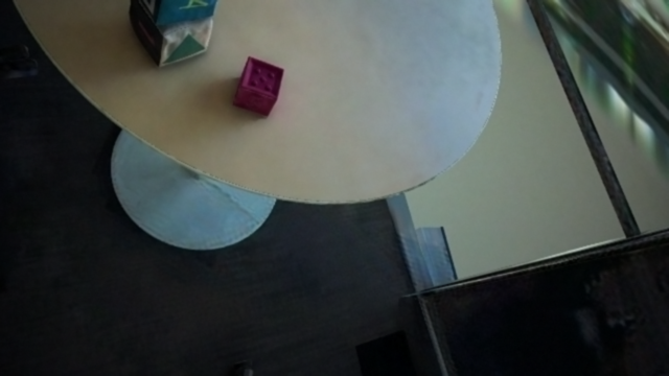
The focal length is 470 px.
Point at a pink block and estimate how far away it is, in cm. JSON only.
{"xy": [252, 86], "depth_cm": 65.8}
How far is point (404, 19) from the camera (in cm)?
91.0
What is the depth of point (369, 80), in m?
0.82
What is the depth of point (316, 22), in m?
0.81
